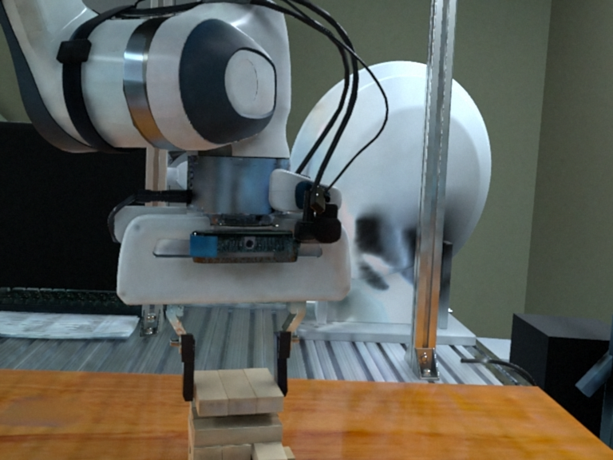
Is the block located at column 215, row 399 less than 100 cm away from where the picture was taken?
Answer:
Yes.
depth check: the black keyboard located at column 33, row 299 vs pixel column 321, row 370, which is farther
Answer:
black keyboard located at column 33, row 299
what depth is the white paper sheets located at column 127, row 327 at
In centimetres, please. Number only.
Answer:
106.5
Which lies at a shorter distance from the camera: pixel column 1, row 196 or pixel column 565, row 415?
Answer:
pixel column 565, row 415
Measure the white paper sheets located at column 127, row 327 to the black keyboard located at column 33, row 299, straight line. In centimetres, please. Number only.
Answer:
19.7
